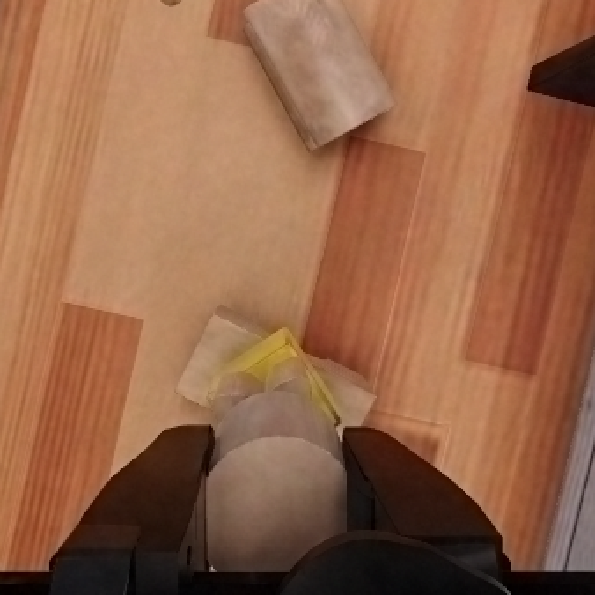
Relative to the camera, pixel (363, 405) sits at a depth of 209 mm.
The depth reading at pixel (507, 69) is 229 mm.
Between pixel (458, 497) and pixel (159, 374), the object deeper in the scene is pixel (159, 374).
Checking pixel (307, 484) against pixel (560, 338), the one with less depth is pixel (307, 484).
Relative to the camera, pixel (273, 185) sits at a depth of 229 mm.
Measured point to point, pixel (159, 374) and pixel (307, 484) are 136 mm apart.
